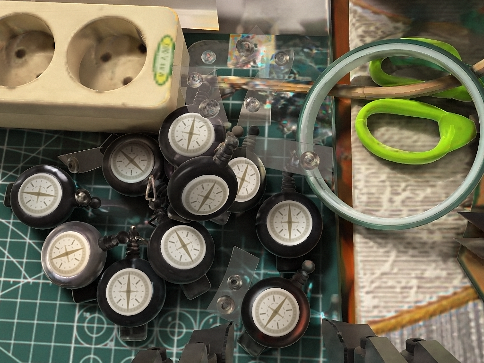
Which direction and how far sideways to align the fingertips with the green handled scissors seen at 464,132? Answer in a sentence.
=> Lining my fingers up with the green handled scissors seen at 464,132 takes a sideways move of 86 millimeters right.
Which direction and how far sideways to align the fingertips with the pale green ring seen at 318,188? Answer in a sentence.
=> Lining my fingers up with the pale green ring seen at 318,188 takes a sideways move of 20 millimeters right.
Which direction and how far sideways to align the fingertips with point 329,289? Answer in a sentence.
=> Lining my fingers up with point 329,289 takes a sideways move of 27 millimeters right.
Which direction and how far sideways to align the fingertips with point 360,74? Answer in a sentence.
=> Lining my fingers up with point 360,74 takes a sideways move of 42 millimeters right.
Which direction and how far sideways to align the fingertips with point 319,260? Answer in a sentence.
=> Lining my fingers up with point 319,260 takes a sideways move of 23 millimeters right.
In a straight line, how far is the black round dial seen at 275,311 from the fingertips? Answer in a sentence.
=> Right now, the black round dial seen at 275,311 is 19 millimeters from the gripper tips.
